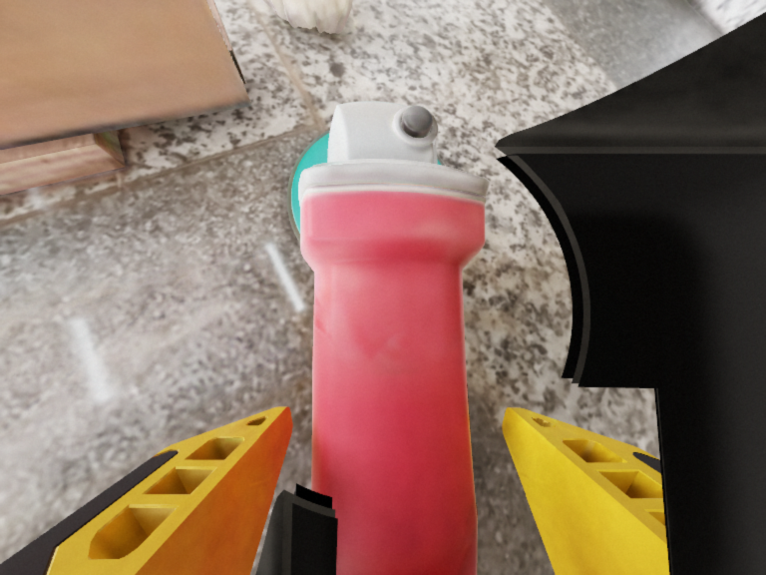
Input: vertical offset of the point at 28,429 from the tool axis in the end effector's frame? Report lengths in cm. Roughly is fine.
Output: down by 3
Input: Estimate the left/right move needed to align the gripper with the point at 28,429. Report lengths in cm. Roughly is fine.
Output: left by 20
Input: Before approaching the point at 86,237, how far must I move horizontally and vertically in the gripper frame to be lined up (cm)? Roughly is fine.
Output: left by 20 / up by 6
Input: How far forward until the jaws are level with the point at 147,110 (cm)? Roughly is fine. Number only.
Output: 11
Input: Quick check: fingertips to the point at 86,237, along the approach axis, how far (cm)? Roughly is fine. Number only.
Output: 8
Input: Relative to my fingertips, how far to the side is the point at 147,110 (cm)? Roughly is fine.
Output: left by 16
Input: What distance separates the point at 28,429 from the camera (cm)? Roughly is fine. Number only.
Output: 13
